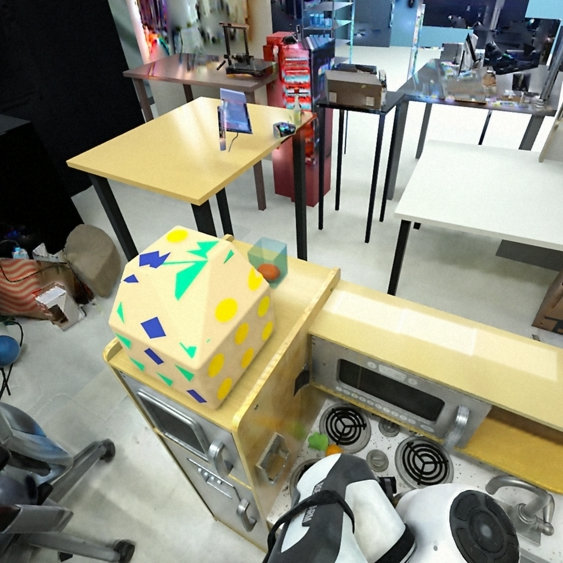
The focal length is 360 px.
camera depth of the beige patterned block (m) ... 0.50
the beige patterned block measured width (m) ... 0.24
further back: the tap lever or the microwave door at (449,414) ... tap lever
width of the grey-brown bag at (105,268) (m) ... 0.30
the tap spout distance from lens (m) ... 0.69
